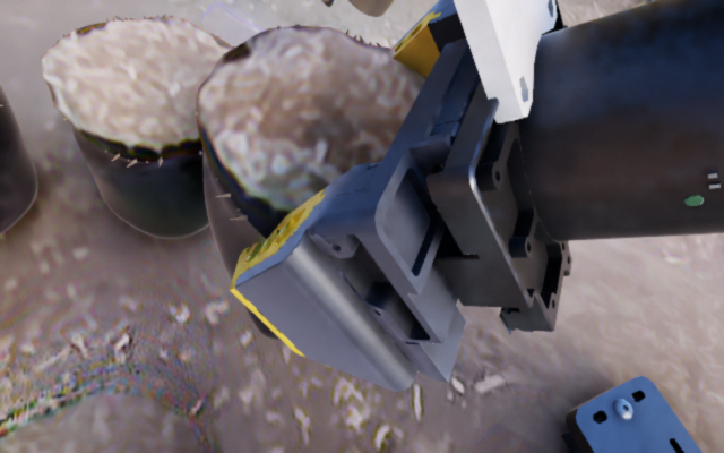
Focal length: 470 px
Estimate how far from the lens the point at x=74, y=107 is. Answer in centimeters.
22.6 centimetres

Say the depth of the point at x=100, y=384. Answer in centimeters.
25.8 centimetres

Tell which is farther away: the point at x=669, y=198 or the point at x=670, y=334.
the point at x=670, y=334

